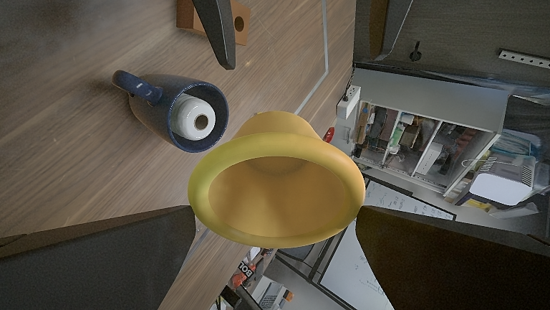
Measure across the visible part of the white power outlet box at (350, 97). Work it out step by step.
Actual size ~ 15.6 cm
Opposite edges: (338, 117), (357, 86)
Apparent size = sqrt((357 - 338)**2 + (117 - 86)**2) = 36 px
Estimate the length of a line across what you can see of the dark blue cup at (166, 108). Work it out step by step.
Actual size ~ 7.2 cm
Opposite edges: (159, 136), (176, 75)
Apparent size = sqrt((176 - 159)**2 + (136 - 75)**2) = 63 px
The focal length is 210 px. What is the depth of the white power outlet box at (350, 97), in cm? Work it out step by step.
Depth = focal length * actual size / apparent size = 210 * 15.6 / 36 = 91.0 cm
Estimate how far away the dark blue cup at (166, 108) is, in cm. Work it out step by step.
Depth = focal length * actual size / apparent size = 210 * 7.2 / 63 = 24.0 cm
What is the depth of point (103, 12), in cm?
22.5
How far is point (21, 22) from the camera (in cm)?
18.6
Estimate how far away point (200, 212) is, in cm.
6.7
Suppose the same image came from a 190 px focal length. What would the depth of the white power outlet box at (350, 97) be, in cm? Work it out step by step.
Depth = focal length * actual size / apparent size = 190 * 15.6 / 36 = 82.3 cm
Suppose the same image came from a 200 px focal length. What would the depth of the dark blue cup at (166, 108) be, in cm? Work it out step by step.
Depth = focal length * actual size / apparent size = 200 * 7.2 / 63 = 22.9 cm
